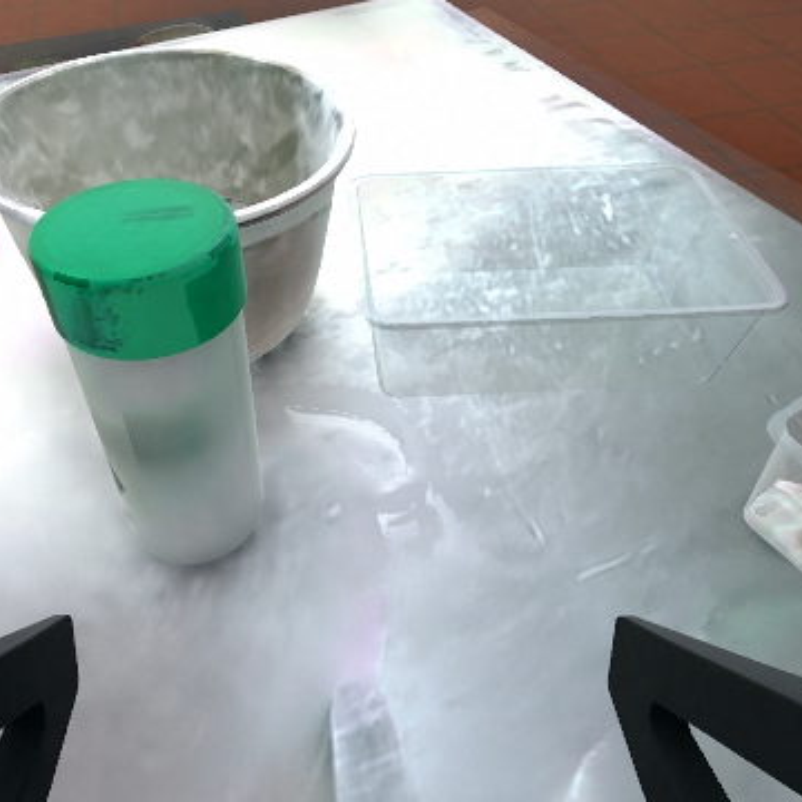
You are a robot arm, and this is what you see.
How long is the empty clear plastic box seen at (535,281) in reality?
192 millimeters
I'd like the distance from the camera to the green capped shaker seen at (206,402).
244 millimeters
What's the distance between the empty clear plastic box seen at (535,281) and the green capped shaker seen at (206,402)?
260 millimeters
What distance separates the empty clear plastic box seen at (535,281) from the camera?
432 millimeters
